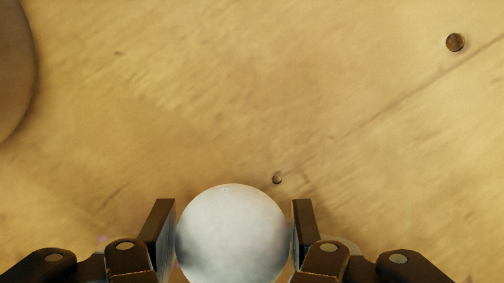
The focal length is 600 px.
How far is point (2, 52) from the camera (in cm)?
20.7
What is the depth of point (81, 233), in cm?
25.6
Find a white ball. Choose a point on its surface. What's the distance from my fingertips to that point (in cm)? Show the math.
Where the fingertips would meet: pixel (233, 224), depth ~ 21.6 cm
White ball: pixel (235, 249), depth ~ 18.6 cm
Ahead = object depth - fingertip depth = 18.6 - 21.6 = -3.0 cm
Right of the fingertips ~ 0.2 cm
Down from the fingertips ~ 0.4 cm
Distance = sqrt(ahead**2 + right**2 + down**2) = sqrt((-3.0)**2 + 0.2**2 + 0.4**2) = 3.0 cm
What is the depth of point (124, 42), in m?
0.234
